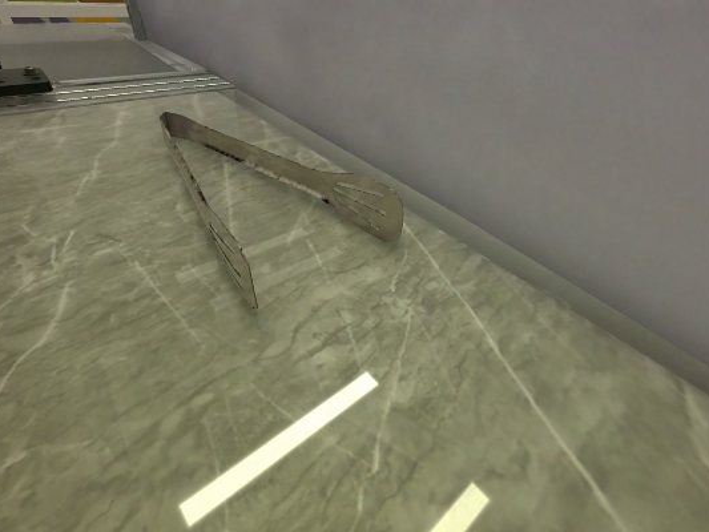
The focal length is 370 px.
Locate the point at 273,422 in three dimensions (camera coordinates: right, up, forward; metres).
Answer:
(-0.035, -0.068, 0.163)

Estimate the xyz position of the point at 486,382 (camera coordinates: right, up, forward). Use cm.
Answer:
(6.6, -5.8, 18.3)

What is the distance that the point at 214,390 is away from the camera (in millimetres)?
174

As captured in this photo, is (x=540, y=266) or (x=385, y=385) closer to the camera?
(x=385, y=385)

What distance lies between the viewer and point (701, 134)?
0.165 meters

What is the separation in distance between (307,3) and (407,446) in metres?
0.379

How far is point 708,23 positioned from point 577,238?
0.118 m

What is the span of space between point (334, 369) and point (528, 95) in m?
0.197

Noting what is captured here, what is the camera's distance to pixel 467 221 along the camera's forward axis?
0.298 metres

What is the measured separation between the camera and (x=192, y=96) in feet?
1.605

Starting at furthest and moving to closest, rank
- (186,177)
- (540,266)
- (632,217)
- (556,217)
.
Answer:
(186,177)
(540,266)
(556,217)
(632,217)

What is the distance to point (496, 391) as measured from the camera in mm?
179

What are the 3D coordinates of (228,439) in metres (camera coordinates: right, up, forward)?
(-0.052, -0.072, 0.157)

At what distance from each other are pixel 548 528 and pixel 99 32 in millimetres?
989

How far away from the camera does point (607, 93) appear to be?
0.189 metres

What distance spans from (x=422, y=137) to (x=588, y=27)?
136 mm

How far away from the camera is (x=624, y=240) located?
8.19 inches

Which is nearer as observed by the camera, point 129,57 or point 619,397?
point 619,397

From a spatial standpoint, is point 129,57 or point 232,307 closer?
point 232,307

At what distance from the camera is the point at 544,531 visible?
135 millimetres

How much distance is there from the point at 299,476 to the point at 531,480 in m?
0.093

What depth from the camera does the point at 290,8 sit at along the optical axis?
1.219 feet

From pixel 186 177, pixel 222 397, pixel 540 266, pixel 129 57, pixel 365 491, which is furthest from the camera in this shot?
pixel 129 57
